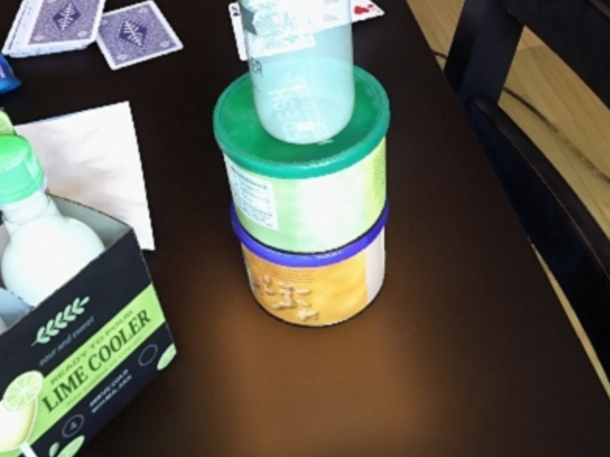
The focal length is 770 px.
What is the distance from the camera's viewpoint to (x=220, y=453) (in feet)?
1.312

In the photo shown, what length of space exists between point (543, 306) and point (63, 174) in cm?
33.6

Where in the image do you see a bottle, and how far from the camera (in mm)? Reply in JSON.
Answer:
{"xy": [297, 16], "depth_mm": 307}

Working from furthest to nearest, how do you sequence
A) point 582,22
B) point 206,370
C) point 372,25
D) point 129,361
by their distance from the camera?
point 372,25 → point 582,22 → point 206,370 → point 129,361

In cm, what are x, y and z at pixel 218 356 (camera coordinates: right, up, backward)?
(-4.9, -7.3, -44.0)

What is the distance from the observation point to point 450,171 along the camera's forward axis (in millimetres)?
526

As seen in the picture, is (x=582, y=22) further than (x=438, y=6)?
No

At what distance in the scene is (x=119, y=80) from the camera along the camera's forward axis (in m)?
0.629

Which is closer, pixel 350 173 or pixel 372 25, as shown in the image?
pixel 350 173

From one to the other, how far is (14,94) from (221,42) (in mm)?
174

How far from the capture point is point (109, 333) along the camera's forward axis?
1.250ft

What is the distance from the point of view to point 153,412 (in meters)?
0.419

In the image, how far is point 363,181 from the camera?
37.7 cm

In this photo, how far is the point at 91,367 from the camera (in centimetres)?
38.2

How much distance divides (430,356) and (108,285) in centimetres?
17.9

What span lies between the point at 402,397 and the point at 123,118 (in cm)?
31.1

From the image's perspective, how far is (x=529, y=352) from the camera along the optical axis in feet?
1.395

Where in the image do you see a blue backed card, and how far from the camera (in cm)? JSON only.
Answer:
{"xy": [147, 41], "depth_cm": 66.1}

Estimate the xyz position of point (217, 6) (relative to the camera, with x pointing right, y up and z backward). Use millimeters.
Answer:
(-79, 199, -693)
